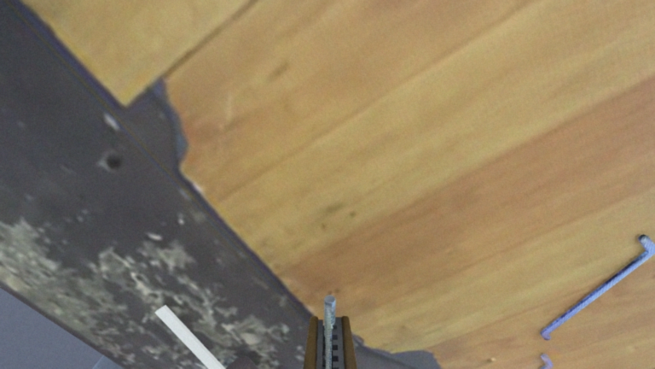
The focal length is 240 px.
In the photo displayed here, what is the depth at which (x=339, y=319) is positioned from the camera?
3.98 inches

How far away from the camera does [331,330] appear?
9.9 cm

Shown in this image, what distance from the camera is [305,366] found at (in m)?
0.084

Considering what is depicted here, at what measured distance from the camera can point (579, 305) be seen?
0.137 meters

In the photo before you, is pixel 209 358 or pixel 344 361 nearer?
pixel 344 361

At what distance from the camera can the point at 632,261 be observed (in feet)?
0.414

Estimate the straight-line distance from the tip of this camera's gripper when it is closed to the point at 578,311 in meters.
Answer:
0.148

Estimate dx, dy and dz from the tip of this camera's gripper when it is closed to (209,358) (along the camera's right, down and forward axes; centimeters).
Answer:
(-6.9, 3.3, 3.2)

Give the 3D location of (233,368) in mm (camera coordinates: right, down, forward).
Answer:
(-59, 116, 151)

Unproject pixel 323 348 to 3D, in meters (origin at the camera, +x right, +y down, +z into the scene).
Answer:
(-0.002, 0.064, 0.093)

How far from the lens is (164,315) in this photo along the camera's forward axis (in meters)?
0.133

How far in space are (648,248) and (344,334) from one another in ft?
0.529

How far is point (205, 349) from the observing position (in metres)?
0.139

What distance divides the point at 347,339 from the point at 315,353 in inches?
0.53

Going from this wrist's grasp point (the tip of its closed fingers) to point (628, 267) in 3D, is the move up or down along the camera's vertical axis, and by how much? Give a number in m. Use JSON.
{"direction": "up", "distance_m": 0.024}

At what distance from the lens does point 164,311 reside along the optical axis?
5.20 inches

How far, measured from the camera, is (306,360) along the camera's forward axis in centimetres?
8.6

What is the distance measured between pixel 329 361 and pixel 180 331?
90mm

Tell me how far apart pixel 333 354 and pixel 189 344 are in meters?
0.099

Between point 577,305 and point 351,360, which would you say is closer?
point 351,360

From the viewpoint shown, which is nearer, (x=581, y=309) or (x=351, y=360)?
(x=351, y=360)

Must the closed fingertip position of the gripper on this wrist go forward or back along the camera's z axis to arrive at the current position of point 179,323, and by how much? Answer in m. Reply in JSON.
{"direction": "forward", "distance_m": 0.027}

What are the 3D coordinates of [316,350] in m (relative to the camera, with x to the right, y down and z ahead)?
(-0.004, 0.062, 0.090)

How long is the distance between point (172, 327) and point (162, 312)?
11 mm
